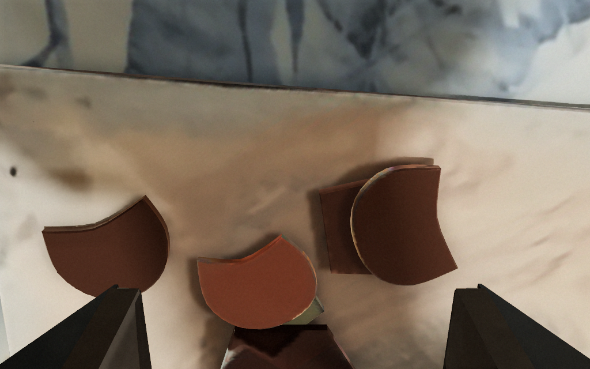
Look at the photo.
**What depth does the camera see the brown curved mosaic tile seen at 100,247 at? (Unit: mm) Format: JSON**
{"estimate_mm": 187}

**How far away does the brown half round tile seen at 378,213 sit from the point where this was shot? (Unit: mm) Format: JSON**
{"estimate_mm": 178}

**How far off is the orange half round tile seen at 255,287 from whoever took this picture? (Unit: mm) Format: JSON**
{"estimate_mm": 191}

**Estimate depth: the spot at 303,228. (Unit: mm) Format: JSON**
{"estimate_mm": 189}

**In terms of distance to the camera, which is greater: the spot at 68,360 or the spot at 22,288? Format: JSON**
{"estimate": "spot at 22,288"}

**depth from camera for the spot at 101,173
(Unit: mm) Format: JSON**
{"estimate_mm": 180}

